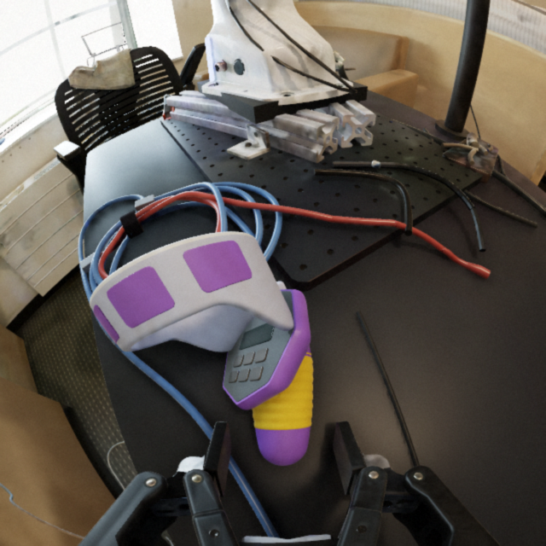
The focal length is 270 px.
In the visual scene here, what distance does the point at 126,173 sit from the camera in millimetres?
333

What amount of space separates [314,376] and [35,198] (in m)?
1.14

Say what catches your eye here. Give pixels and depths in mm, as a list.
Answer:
- cloth (114, 70): 653 mm
- cord (429, 173): 244 mm
- office chair (73, 153): 510 mm
- toy (246, 310): 101 mm

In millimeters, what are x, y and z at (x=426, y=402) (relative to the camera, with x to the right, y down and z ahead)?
(99, 83, 141)

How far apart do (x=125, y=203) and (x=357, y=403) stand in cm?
31.4

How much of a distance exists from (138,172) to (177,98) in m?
0.15

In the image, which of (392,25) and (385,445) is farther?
(392,25)

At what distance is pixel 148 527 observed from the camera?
7.0 cm

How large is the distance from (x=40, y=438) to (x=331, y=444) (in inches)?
32.02

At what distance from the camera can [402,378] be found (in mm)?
153

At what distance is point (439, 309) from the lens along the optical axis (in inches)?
7.05

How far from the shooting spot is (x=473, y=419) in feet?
0.42

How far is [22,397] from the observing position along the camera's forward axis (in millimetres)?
496

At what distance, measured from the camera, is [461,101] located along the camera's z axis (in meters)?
0.30

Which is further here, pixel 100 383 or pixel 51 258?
pixel 51 258

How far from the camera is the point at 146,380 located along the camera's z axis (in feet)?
0.54

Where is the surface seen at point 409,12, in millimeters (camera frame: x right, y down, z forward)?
(602, -1145, 688)
